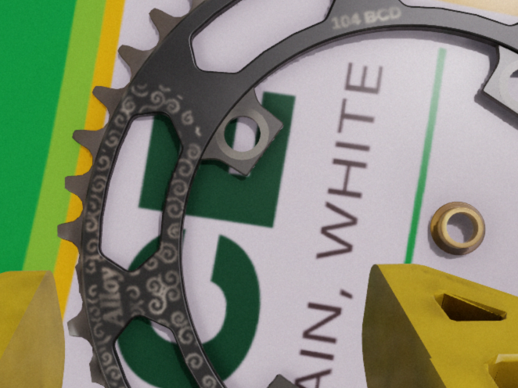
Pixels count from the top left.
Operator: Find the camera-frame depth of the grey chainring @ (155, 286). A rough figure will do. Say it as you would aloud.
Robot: Twenty-two centimetres.
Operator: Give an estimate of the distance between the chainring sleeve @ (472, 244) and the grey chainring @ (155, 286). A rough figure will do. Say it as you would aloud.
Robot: Eight centimetres.
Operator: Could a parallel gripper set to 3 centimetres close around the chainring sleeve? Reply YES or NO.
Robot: YES.
